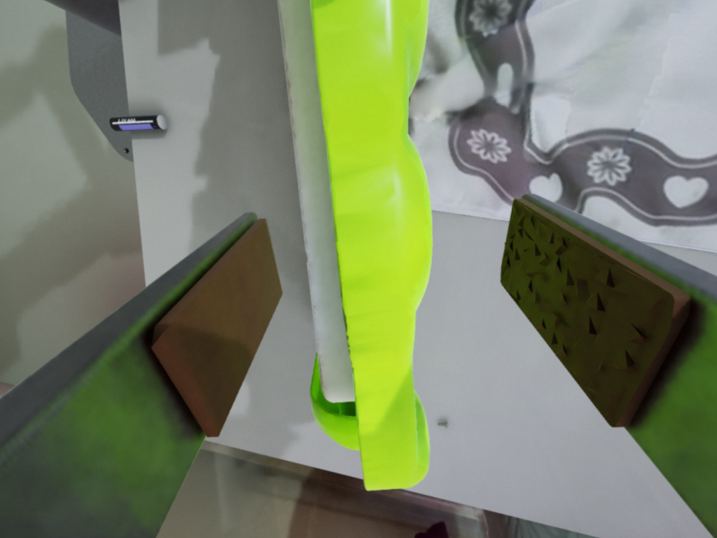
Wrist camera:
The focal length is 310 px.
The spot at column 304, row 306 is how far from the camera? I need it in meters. 0.264
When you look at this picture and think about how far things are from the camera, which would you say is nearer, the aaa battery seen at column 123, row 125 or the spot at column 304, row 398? aaa battery seen at column 123, row 125
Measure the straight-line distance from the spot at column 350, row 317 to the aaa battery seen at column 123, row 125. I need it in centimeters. 27.3
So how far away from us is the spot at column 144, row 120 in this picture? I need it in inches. 9.1
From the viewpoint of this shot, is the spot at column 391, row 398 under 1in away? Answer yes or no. no
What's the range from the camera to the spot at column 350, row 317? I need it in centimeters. 7.0
